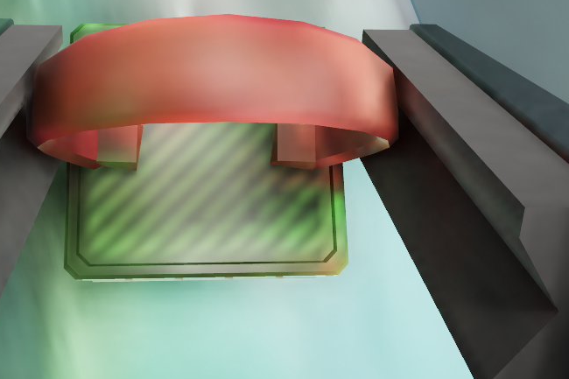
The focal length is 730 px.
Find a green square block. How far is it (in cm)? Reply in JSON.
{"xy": [235, 166], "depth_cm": 11.7}
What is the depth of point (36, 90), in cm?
9.0
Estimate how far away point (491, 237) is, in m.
0.073
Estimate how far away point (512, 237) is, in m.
0.062
